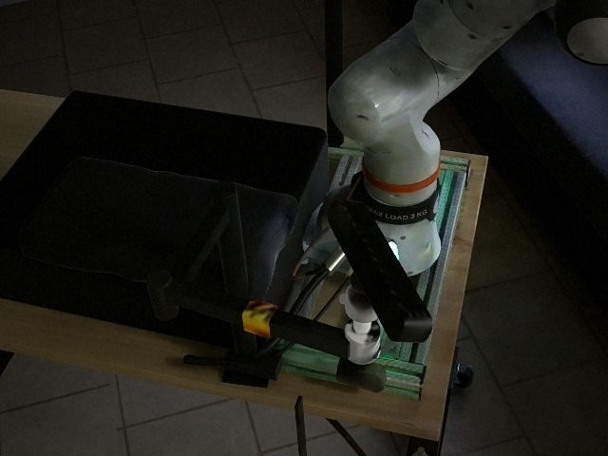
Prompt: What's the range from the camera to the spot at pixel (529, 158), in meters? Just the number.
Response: 2.45

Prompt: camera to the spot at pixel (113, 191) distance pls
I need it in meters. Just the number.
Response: 1.28

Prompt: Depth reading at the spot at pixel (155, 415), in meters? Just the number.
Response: 2.09

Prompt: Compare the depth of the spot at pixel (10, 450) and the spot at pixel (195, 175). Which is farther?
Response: spot at pixel (10, 450)

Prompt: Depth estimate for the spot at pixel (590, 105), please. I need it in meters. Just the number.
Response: 2.18

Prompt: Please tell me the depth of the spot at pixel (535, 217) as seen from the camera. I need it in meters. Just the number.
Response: 2.49

